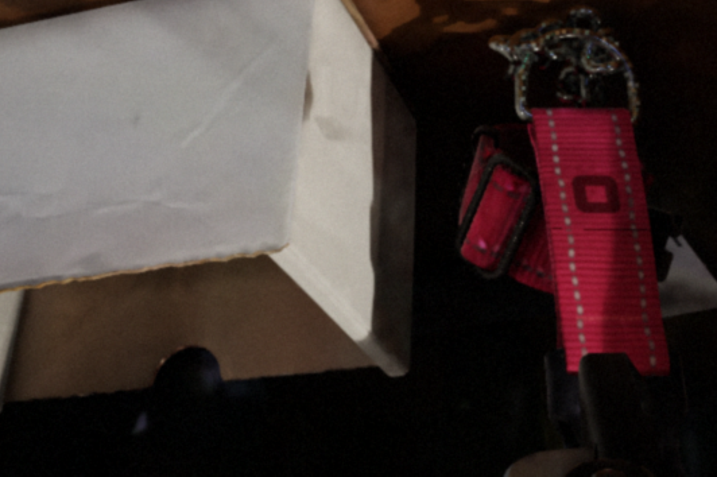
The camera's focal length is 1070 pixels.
From the fingertips, the distance to the white open box located at [76, 177] comes to 0.17 meters.
The gap from the gripper tips to the pink collar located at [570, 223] is around 0.09 meters.
The sideways and vertical offset from the gripper's axis to the surface at [97, 427] is 0.21 meters left and 0.15 meters down.
